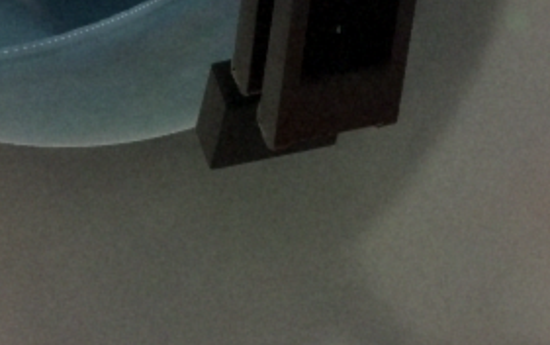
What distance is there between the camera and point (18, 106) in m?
0.76

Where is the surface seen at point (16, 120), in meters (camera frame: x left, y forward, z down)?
(0.041, 0.766, -0.008)

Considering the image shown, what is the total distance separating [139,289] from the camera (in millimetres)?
807

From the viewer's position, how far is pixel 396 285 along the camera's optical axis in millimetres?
788

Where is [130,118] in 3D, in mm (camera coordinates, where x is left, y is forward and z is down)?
(23, 767, -9)

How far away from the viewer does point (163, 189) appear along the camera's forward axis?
81.5 centimetres

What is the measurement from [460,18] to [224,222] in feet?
0.17

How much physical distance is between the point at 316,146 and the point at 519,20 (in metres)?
0.12

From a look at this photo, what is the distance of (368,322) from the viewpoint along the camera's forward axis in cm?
78.6

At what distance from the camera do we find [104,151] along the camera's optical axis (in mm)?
824

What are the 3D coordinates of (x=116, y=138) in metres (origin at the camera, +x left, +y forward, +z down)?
(0.025, 0.778, -0.006)

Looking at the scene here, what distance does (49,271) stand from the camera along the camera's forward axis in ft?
2.68

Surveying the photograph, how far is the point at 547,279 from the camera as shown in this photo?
777mm

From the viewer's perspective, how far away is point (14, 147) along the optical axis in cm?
83.2

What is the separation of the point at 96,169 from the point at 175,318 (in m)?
0.04

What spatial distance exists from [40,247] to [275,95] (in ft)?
0.58
